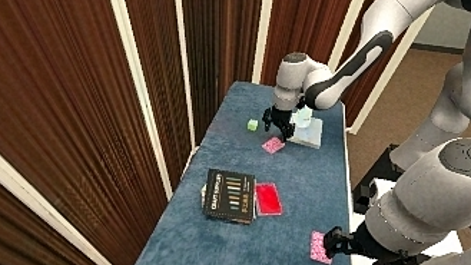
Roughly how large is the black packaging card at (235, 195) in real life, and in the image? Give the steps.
Real span ≈ 17.1 cm
Edges: (205, 190), (253, 198)
Span in the image = √((253 - 205)² + (198 - 190)²) = 49 px
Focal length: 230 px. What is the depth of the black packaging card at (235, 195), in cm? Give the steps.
Depth = focal length · real span / span in the image = 230 · 17.1 / 49 = 80.3 cm
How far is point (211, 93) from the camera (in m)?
1.64
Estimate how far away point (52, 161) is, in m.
0.64
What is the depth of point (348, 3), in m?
1.31
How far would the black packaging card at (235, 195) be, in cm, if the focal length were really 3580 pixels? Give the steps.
Depth = focal length · real span / span in the image = 3580 · 17.1 / 49 = 1249.3 cm
